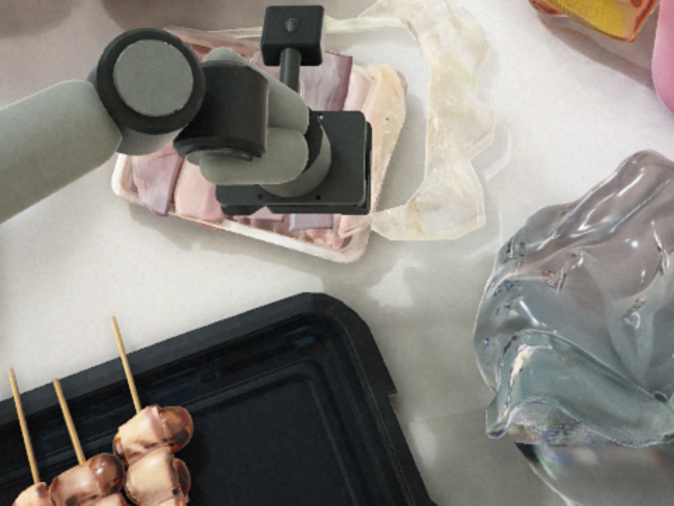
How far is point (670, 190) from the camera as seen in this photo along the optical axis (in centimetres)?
101.2

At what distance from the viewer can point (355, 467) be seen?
41.81 inches

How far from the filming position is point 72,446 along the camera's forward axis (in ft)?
3.582

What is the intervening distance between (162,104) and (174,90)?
0.038ft

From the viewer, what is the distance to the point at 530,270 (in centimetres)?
100.8

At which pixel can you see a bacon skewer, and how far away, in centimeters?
(164,471), 103.9 centimeters

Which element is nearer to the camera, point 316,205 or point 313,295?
point 316,205

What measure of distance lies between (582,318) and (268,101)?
0.252m

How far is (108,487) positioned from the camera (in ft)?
3.435

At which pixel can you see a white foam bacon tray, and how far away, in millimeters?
(347, 255), 1113 millimeters

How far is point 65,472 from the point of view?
1057mm

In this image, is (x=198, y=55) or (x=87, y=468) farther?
(x=198, y=55)

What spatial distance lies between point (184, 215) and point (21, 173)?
337mm

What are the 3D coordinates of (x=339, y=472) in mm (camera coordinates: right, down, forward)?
(2, 161, 1064)

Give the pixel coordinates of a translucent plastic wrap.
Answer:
[455,200]

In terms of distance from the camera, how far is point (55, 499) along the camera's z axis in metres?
1.044

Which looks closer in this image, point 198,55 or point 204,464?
point 204,464

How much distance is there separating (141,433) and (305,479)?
12.5 centimetres

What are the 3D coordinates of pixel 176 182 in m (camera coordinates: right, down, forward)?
(-0.128, -0.057, 1.159)

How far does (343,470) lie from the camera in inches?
41.83
